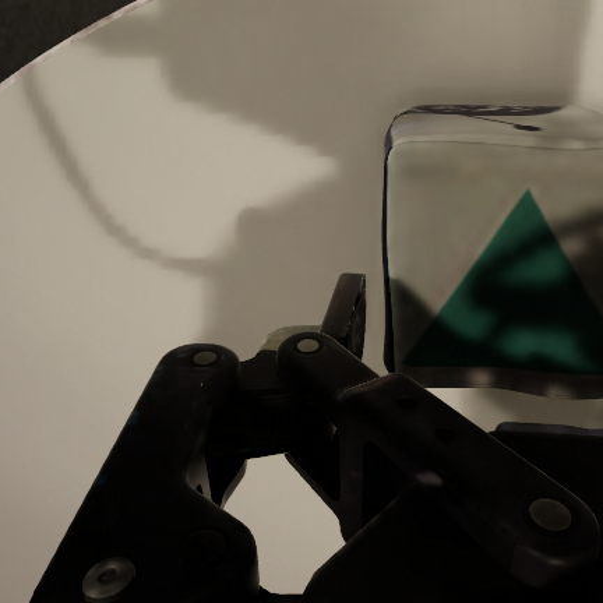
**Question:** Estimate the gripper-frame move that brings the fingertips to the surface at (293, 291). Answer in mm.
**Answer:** 83 millimetres to the left; 39 millimetres down; 79 millimetres forward

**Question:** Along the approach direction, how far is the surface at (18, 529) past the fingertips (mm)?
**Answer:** 79 millimetres

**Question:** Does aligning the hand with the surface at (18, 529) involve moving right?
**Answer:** nope

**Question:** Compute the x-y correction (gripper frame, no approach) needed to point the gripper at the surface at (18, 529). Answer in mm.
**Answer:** 258 millimetres to the left; 200 millimetres down

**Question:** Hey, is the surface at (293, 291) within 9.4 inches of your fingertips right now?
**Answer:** yep

